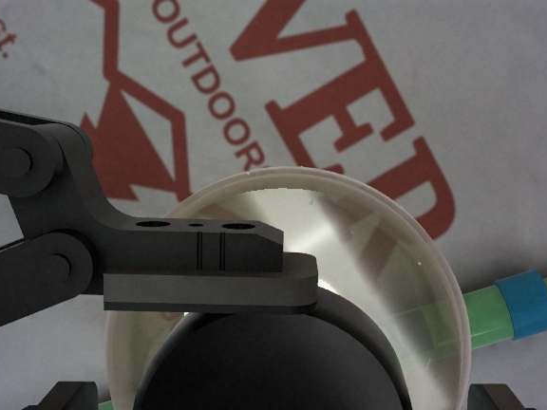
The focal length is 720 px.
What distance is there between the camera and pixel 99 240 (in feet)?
0.423

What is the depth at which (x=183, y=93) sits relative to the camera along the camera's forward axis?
312 mm

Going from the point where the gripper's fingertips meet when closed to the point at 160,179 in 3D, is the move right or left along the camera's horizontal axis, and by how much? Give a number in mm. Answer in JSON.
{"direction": "left", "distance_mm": 52}

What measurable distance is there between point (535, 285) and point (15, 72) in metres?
0.240

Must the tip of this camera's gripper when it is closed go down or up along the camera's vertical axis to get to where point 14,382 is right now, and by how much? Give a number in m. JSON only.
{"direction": "down", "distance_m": 0.036}

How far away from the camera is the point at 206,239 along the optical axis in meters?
0.128

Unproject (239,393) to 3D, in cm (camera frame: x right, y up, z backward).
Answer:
(-0.6, -3.6, -13.8)

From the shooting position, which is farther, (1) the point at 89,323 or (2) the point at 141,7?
(1) the point at 89,323

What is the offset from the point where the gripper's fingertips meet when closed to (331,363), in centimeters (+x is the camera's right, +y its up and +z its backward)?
(0.9, 1.6, 1.5)

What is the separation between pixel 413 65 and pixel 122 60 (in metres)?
0.125

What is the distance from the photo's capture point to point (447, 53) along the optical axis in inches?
12.02

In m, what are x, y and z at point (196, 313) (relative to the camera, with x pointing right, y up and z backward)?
(-0.015, -0.022, -0.143)

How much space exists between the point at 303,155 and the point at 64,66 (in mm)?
110

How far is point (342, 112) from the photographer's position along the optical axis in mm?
311

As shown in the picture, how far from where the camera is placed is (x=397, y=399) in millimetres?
135

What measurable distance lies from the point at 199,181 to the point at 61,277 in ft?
0.643

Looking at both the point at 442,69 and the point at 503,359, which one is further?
the point at 503,359

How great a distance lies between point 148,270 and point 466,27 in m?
0.222

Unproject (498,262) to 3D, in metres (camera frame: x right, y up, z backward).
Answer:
(0.102, -0.026, -0.319)

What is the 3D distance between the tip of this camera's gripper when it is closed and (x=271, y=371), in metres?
0.020

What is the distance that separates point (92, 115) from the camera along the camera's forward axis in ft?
1.030

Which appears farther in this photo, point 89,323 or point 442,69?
point 89,323

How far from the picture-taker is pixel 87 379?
1.092ft

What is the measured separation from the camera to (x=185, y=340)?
0.449 ft

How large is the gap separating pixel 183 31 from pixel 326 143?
3.06 inches
